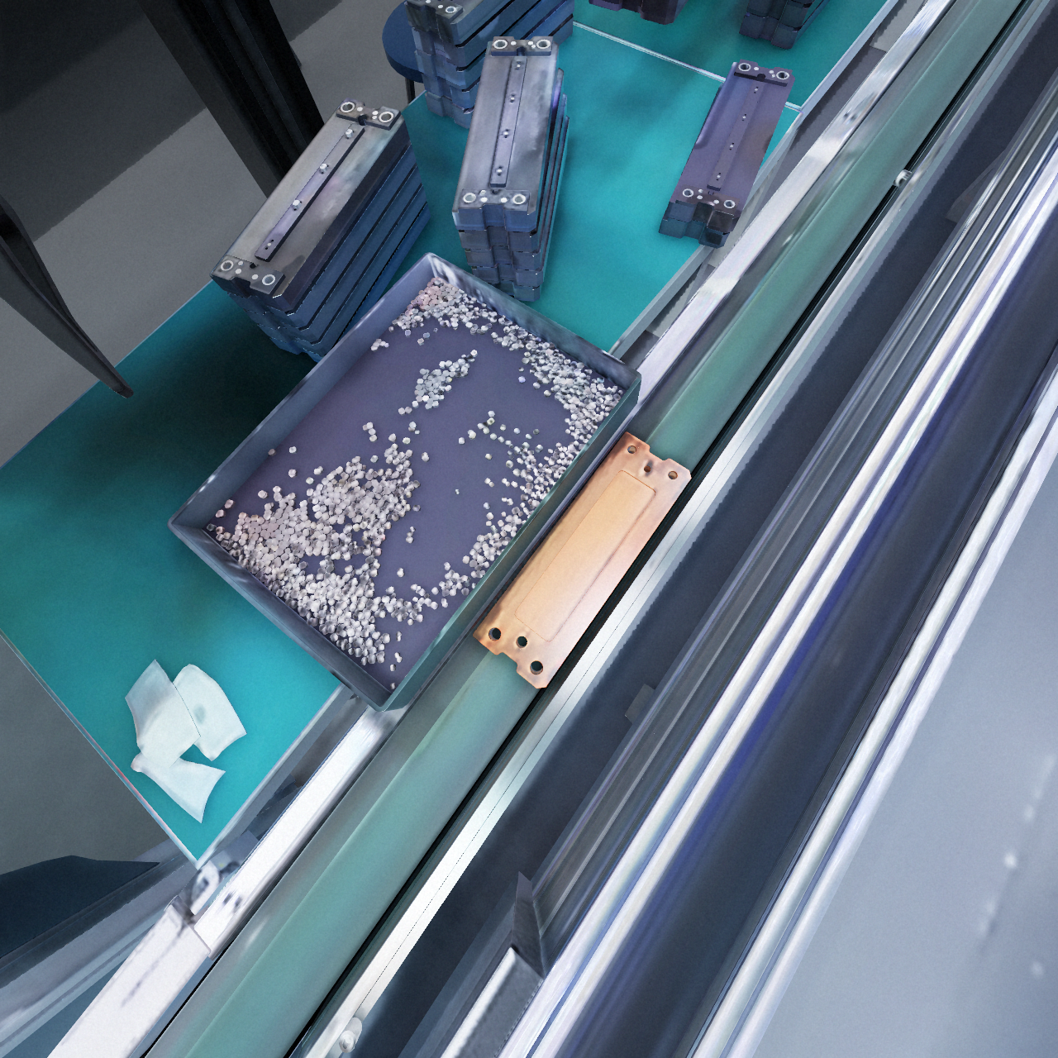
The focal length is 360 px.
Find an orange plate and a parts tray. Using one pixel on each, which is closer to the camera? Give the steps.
Orange plate: at (649, 488), depth ≈ 23.8 cm
Parts tray: at (361, 387), depth ≈ 26.6 cm
Compare the depths: 23.8 < 26.6
Closer: orange plate
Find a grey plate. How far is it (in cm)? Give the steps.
Pixel: (521, 140)
Opposite edges: (469, 128), (547, 139)
Apparent size = √((547 − 469)² + (139 − 128)²) = 79 px
Real size ≈ 5.5 cm
Depth = focal length × real size ÷ apparent size = 360 × 5.5 ÷ 79 = 25.1 cm
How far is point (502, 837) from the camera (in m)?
0.375
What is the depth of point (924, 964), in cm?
33.6
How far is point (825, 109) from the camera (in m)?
0.607
